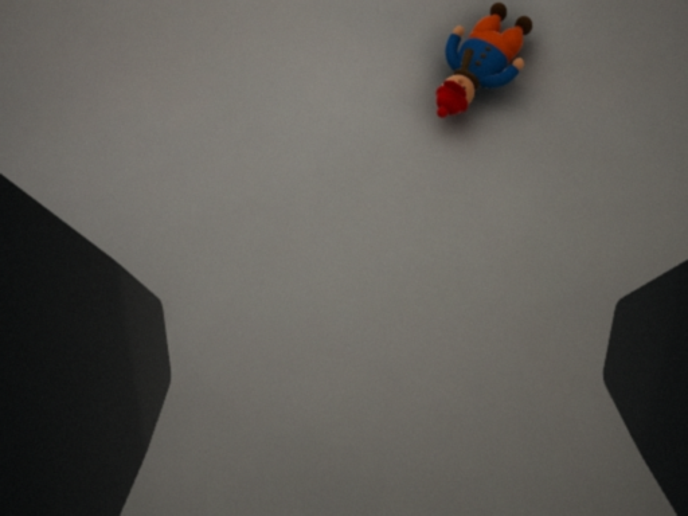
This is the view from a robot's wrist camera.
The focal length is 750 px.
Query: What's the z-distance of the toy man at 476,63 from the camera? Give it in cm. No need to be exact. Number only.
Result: 22
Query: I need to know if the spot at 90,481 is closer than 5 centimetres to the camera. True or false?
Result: false
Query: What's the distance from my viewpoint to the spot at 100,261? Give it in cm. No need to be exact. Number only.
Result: 7
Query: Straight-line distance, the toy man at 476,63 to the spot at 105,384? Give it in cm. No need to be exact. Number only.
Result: 17
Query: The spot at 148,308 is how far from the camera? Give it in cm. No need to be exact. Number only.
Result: 8
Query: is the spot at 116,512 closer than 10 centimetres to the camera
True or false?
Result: true
